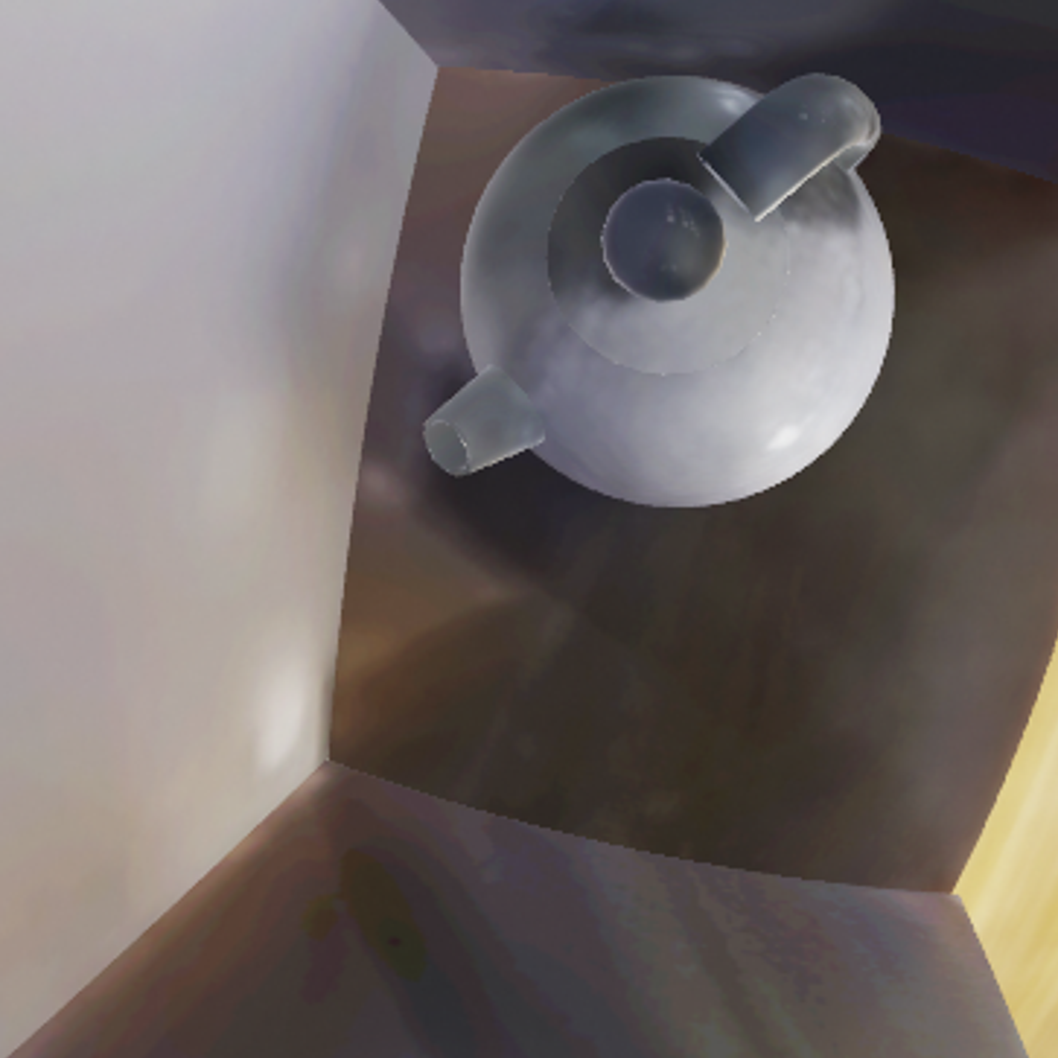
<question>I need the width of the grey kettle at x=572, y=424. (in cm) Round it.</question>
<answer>around 11 cm</answer>
